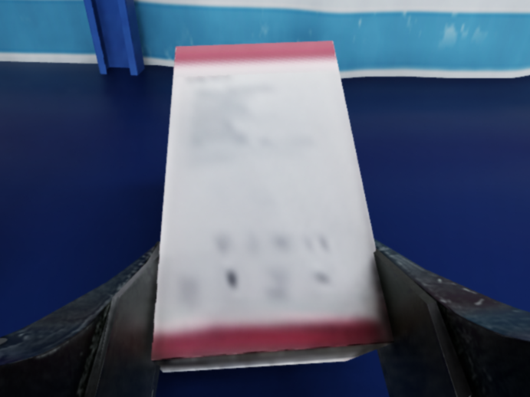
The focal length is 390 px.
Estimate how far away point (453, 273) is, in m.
0.212
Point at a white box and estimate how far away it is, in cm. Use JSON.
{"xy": [241, 210], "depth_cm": 13.2}
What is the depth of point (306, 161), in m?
0.141
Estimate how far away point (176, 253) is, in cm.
12.5
